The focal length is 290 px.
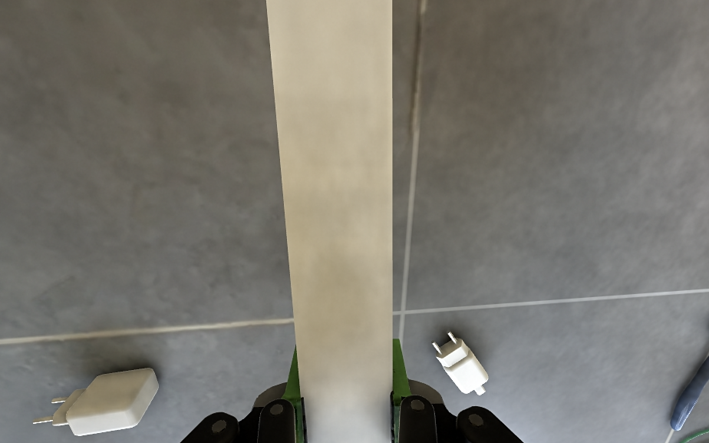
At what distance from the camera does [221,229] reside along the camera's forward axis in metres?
0.235

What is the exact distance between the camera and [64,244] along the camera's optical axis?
0.726ft

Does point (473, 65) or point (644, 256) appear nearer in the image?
point (473, 65)

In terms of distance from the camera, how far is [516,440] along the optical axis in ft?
0.294

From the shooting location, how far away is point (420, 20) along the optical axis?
0.689ft

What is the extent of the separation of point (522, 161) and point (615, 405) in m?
0.364

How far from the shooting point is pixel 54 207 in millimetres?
212

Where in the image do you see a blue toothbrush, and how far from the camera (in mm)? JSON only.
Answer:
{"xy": [707, 371], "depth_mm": 367}

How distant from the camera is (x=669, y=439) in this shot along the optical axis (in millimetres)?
419

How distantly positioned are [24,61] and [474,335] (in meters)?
0.424

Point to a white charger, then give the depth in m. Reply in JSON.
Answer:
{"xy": [107, 397], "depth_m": 0.232}

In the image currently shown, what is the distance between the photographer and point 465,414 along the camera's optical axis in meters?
0.099

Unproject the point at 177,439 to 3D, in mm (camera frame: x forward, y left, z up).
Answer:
(295, 181, -223)

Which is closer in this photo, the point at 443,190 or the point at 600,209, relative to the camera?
the point at 443,190

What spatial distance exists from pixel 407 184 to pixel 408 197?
0.038 ft

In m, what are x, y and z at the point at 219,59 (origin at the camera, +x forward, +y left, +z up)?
(0.199, 0.093, 0.111)

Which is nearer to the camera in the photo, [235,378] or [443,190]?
[443,190]

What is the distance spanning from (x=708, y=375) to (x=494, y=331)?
302mm

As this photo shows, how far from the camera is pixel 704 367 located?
0.370m
